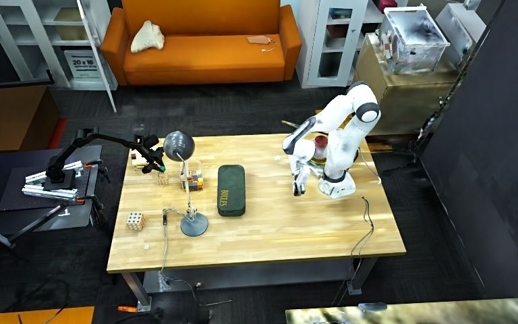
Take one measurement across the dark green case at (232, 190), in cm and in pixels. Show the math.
Actual size ~ 15.9 cm
Endpoints: (217, 190), (245, 190)
Size in pixels = 245 - 217 = 28 px
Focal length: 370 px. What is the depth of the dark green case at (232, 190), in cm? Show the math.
Depth = focal length * actual size / size in pixels = 370 * 15.9 / 28 = 210.1 cm
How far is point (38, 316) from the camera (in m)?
2.405
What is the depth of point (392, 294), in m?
2.568
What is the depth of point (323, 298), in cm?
253.6
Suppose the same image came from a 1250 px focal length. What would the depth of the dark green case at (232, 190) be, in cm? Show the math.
Depth = focal length * actual size / size in pixels = 1250 * 15.9 / 28 = 709.8 cm
